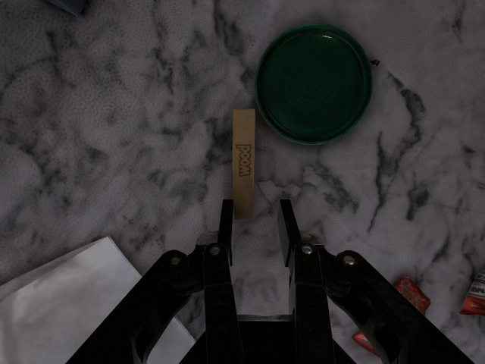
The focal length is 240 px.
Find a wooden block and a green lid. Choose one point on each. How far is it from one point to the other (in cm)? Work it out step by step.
Wooden block: pixel (244, 180), depth ~ 16.0 cm
Green lid: pixel (323, 73), depth ~ 17.5 cm
Difference across the image ~ 9.9 cm
Depth difference = 17.5 - 16.0 = 1.5 cm
Total distance = sqrt(difference across the image**2 + depth difference**2) = sqrt(9.9**2 + 1.5**2) = 10.0 cm
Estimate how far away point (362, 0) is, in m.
0.178
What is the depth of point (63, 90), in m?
0.182
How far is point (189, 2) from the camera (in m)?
0.178
